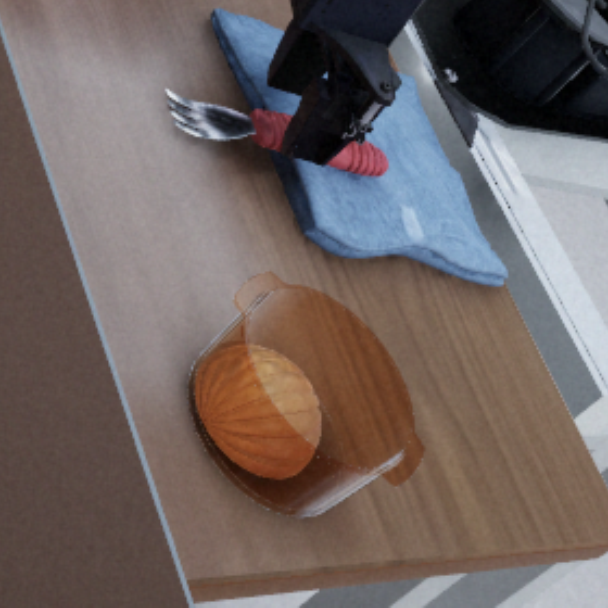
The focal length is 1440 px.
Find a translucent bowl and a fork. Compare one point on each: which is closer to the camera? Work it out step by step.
Translucent bowl: at (370, 407), depth ≈ 58.4 cm
Fork: at (263, 129), depth ≈ 66.7 cm
Comparison: 58.4 < 66.7
Answer: translucent bowl
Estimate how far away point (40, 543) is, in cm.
31.7
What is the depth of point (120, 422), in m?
0.36
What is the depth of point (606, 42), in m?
0.88
